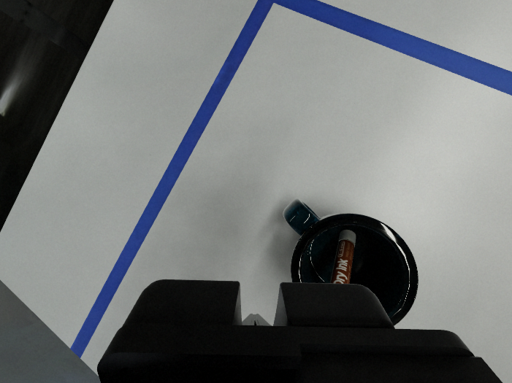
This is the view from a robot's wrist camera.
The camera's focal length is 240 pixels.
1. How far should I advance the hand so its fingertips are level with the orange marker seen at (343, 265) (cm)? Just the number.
8.3
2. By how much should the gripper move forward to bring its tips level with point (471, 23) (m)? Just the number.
0.221
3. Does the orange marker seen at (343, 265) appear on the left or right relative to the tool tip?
right
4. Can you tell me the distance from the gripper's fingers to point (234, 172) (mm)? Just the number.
215
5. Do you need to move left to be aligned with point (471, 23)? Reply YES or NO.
NO
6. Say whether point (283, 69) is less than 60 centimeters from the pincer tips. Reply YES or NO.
YES
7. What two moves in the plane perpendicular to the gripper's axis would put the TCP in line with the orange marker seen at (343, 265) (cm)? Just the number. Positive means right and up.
[8.7, -2.6]
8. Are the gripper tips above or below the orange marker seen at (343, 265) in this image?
below
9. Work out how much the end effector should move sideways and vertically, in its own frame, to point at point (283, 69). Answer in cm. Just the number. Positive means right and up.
[3.7, 15.9]
